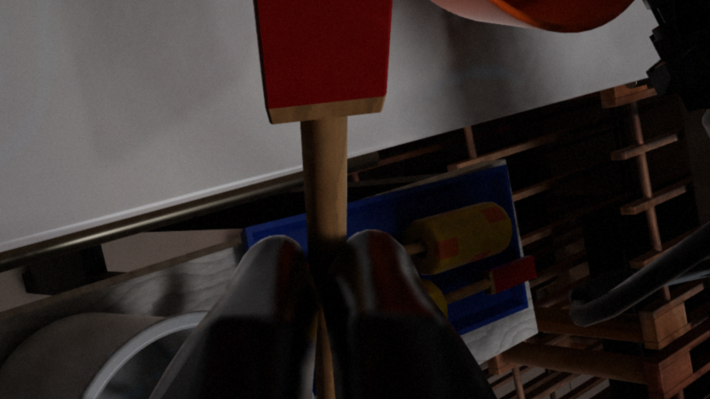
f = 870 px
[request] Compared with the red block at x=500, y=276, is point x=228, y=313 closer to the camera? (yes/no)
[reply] Yes
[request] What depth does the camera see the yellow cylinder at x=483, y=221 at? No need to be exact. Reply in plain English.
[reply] The depth is 43 centimetres.
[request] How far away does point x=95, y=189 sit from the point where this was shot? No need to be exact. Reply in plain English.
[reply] Somewhere near 24 centimetres.
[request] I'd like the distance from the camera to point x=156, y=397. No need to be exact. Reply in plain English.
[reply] It's 8 centimetres away.
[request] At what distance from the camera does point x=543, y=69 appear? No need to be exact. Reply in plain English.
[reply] Somewhere near 37 centimetres.
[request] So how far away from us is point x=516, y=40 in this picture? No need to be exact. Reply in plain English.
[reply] Around 36 centimetres.
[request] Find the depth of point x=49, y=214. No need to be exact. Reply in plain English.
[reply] Point x=49, y=214 sits about 23 centimetres away.
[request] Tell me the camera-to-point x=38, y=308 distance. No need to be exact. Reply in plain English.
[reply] It's roughly 31 centimetres from the lens.
